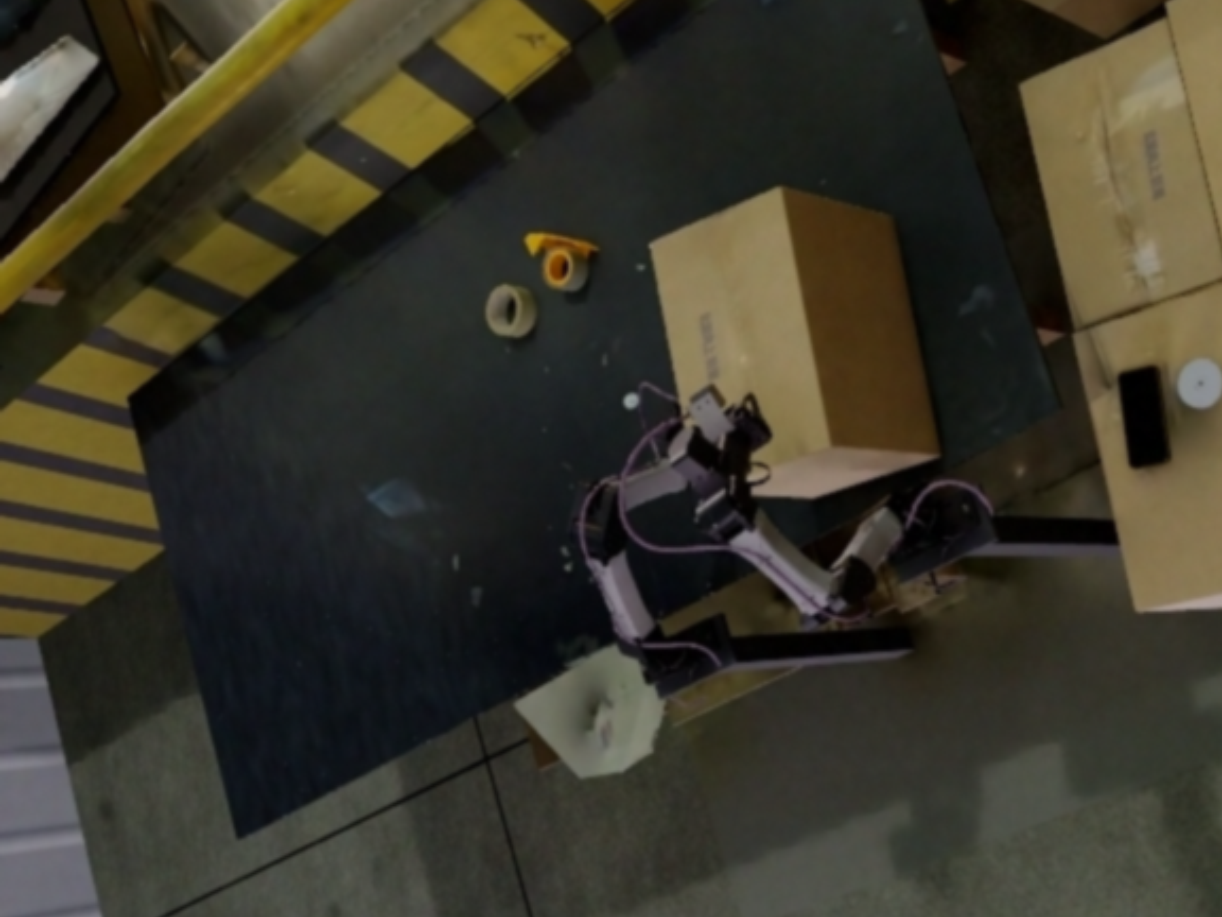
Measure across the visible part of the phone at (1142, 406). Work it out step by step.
Real span: about 16.8 cm
Edges: (1137, 367), (1150, 466)
Span in the image = sqrt((1150 - 1137)^2 + (466 - 367)^2) = 100 px
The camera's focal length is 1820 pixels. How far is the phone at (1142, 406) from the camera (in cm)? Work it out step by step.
Depth = focal length * real span / span in the image = 1820 * 16.8 / 100 = 305.8 cm
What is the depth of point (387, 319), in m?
4.05
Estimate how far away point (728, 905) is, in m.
4.46
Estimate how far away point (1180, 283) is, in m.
2.99
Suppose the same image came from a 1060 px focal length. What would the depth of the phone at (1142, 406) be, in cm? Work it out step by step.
Depth = focal length * real span / span in the image = 1060 * 16.8 / 100 = 178.1 cm
